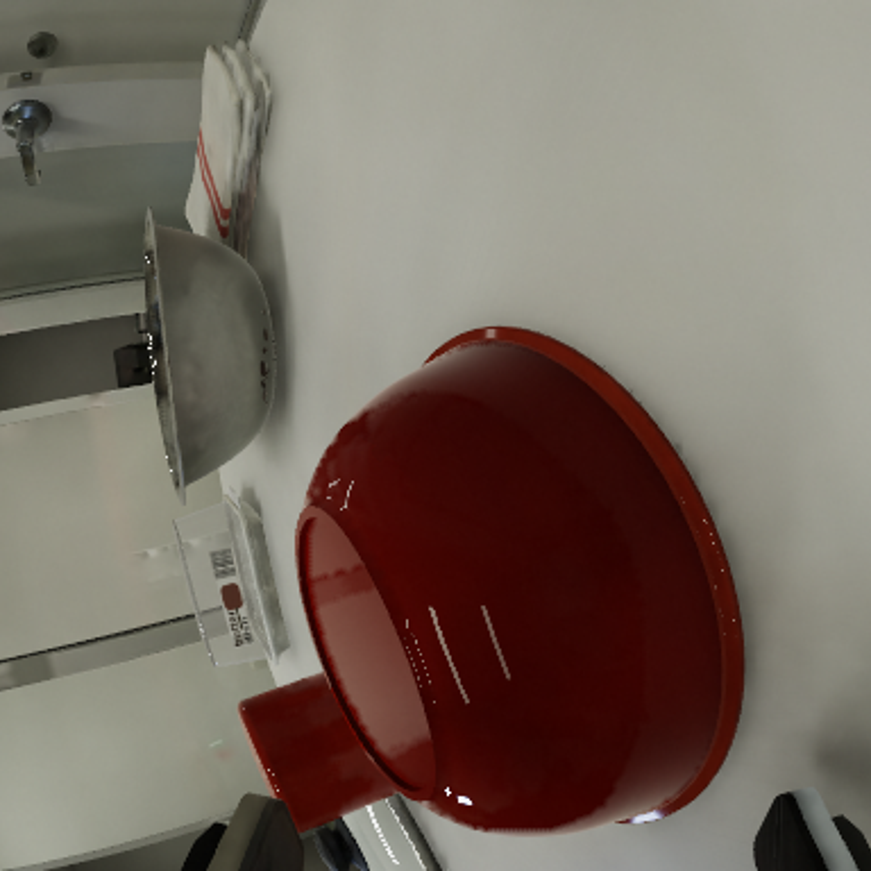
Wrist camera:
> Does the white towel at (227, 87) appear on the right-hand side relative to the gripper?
No.
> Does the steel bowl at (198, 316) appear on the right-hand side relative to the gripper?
No.
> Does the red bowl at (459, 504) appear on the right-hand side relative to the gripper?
No.
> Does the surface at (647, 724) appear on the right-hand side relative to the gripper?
Yes.
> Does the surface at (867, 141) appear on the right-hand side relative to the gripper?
Yes.
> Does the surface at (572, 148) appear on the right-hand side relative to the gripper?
Yes.
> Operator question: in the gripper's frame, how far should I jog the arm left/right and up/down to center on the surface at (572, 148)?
1.1 cm right / 11.8 cm up.
